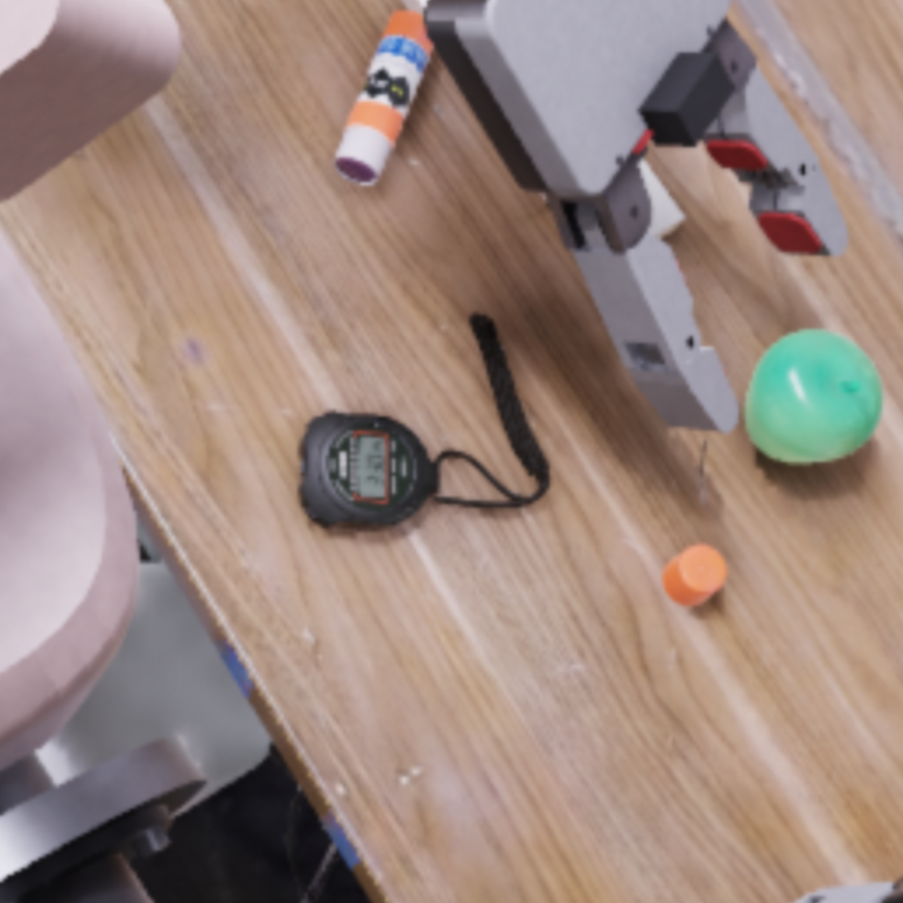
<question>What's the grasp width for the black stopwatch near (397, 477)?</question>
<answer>7 centimeters</answer>
